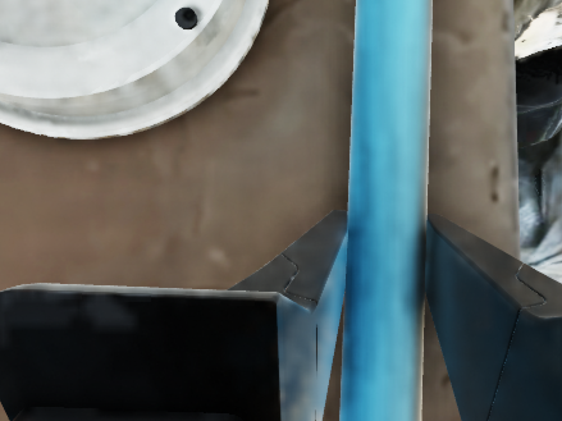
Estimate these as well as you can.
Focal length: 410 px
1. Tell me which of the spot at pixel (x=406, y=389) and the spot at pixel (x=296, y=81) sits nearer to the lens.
Going with the spot at pixel (x=406, y=389).
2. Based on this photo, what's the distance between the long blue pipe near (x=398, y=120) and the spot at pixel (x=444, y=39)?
My estimate is 2.2 inches.
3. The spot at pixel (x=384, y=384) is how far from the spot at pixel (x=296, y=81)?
Roughly 3.6 inches in a straight line.
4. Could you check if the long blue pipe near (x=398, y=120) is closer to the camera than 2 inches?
Nope
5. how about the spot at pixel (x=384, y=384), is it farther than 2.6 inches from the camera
Yep
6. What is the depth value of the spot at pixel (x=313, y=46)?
Close to 5.1 inches.
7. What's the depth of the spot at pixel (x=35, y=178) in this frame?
5.2 inches from the camera.
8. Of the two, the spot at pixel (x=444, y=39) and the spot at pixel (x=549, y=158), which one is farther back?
The spot at pixel (x=549, y=158), I'd say.
